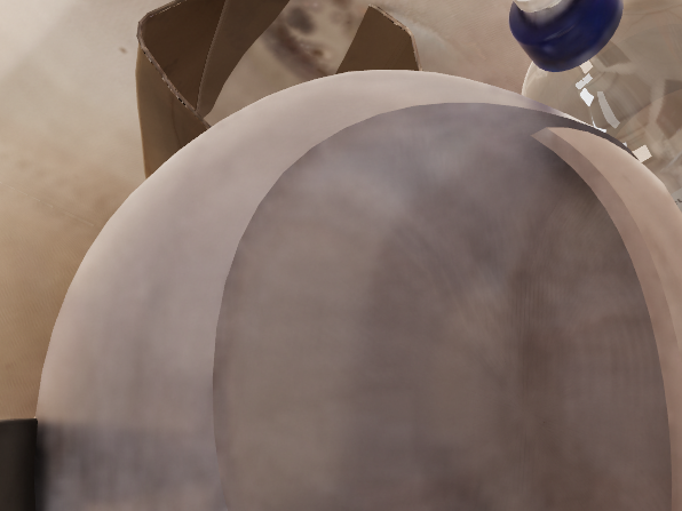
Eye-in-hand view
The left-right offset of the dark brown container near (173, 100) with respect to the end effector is 7.6 cm left.
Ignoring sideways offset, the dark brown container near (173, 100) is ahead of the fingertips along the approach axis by 20.6 cm.
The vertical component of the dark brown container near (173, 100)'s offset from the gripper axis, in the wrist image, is 4.9 cm up.
